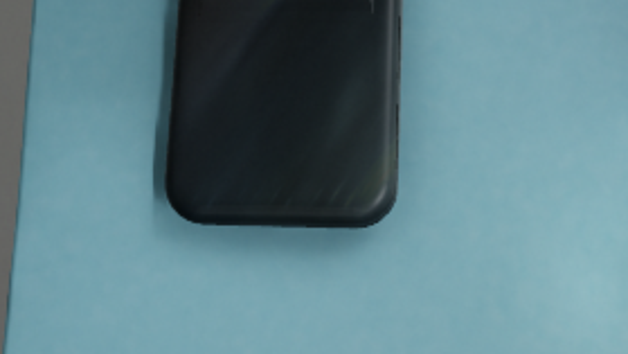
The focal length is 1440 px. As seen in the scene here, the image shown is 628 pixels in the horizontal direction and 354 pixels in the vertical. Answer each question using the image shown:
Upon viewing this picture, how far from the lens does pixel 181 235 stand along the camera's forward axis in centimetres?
13.6

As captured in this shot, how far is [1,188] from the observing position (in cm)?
43.2

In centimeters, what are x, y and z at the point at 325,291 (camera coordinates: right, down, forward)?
(0.1, 1.1, 13.3)

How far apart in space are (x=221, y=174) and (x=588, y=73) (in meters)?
0.036

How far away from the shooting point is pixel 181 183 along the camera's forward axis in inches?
5.33

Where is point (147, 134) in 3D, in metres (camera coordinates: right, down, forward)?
(-0.016, -0.004, 0.140)

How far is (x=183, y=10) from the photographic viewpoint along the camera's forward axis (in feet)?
0.463

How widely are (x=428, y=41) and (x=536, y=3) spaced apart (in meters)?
0.011

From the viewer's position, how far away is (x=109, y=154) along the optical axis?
13.9 centimetres

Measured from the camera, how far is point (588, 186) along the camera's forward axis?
0.135 m

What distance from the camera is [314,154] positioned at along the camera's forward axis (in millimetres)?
134

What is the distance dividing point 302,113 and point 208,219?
0.043 feet

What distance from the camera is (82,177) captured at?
0.455 ft

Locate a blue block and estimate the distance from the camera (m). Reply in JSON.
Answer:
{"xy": [156, 328], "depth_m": 0.134}

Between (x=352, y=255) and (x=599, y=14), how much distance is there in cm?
3.4
